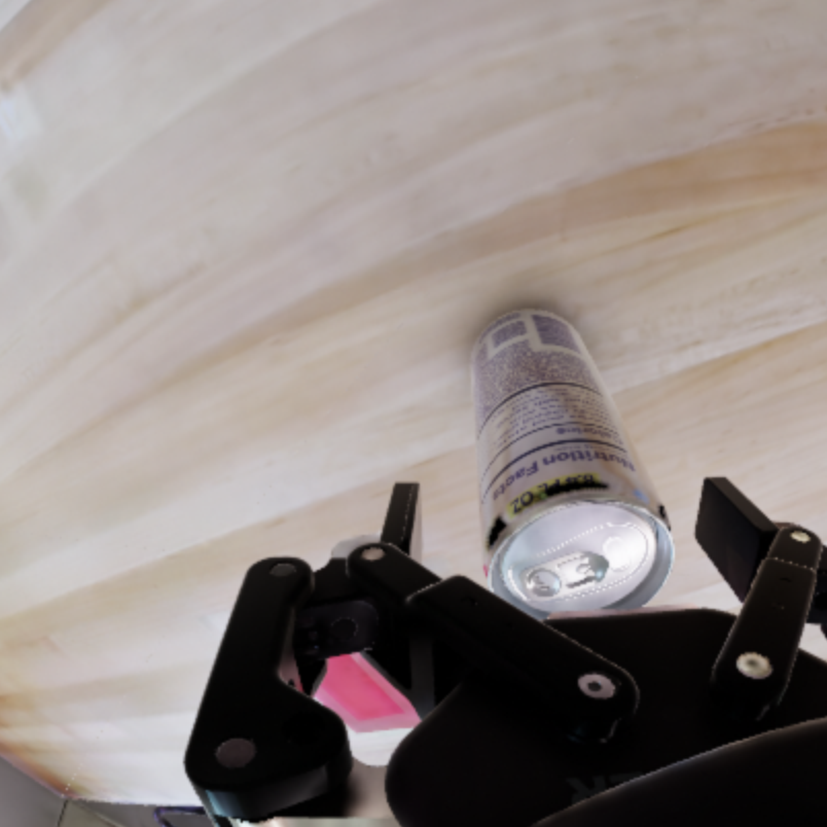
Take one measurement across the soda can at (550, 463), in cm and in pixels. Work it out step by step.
True size ≈ 4.9 cm
Edges: (477, 468), (641, 457)
Apparent size = √((641 − 477)² + (468 − 457)²) = 164 px
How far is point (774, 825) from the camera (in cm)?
3.1
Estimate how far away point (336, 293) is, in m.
0.234
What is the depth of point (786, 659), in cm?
7.2
